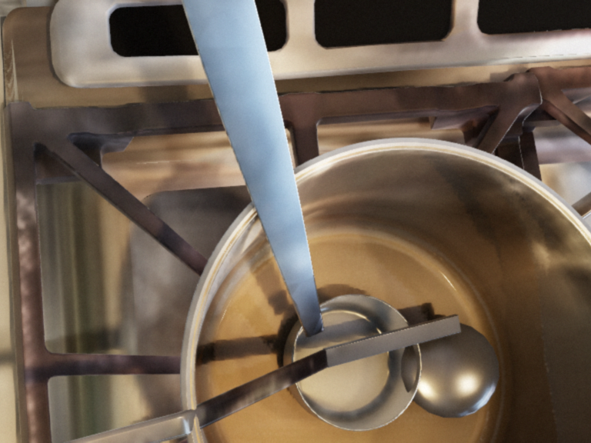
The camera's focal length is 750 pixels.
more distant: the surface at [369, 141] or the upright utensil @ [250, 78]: The surface at [369, 141]
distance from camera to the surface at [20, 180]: 35.1 centimetres
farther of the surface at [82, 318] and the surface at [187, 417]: The surface at [82, 318]
